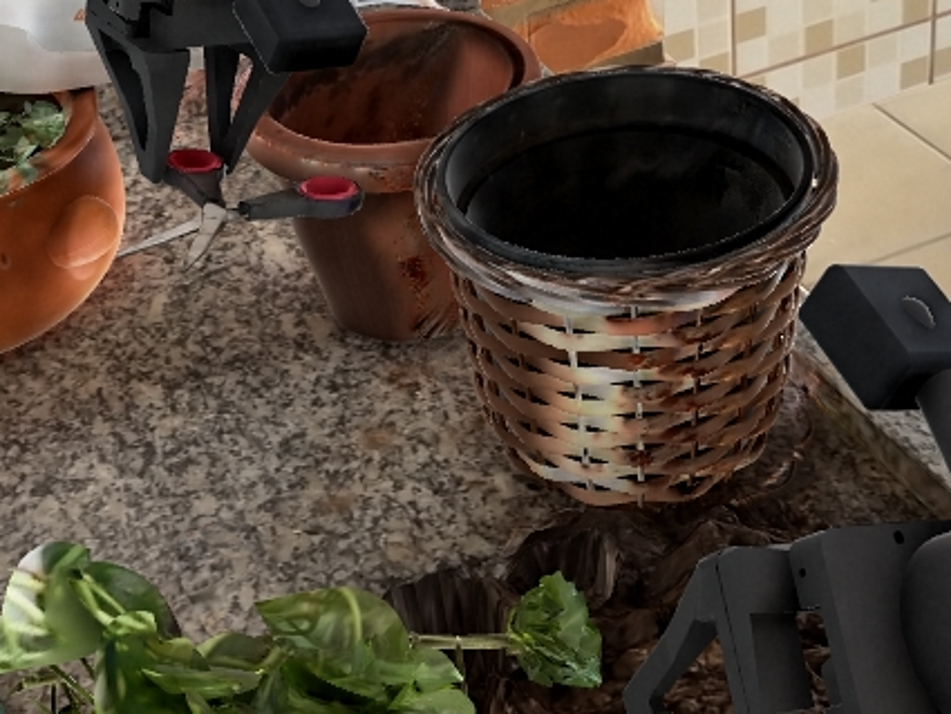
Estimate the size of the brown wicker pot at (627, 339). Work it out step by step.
Physical span ~ 23.0 cm
Opposite edges: (588, 69), (726, 483)
Span in pixels = sqrt((726 - 588)**2 + (483 - 69)**2) = 436 px
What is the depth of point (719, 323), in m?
1.002
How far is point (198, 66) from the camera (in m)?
1.253
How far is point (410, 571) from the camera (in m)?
1.053
